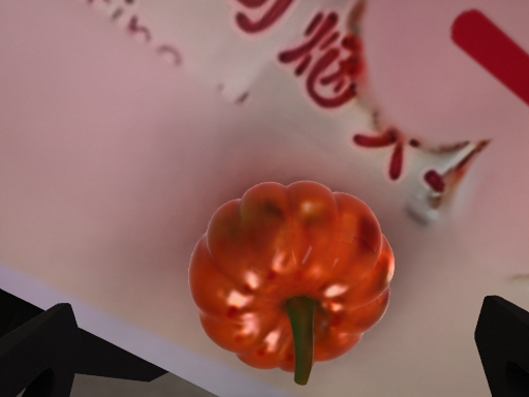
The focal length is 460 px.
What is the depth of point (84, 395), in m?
1.313
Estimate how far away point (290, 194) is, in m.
0.181
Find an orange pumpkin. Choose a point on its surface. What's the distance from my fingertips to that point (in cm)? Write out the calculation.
Where the fingertips would meet: pixel (276, 318), depth ≈ 11.3 cm
Orange pumpkin: pixel (311, 295), depth ≈ 17.7 cm
Forward = object depth - fingertip depth = 17.7 - 11.3 = 6.4 cm
Right of the fingertips ≈ 1.5 cm
Down from the fingertips ≈ 0.8 cm
Distance = sqrt(forward^2 + right^2 + down^2) = sqrt(6.4^2 + 1.5^2 + 0.8^2) = 6.6 cm
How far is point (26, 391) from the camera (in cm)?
10.0
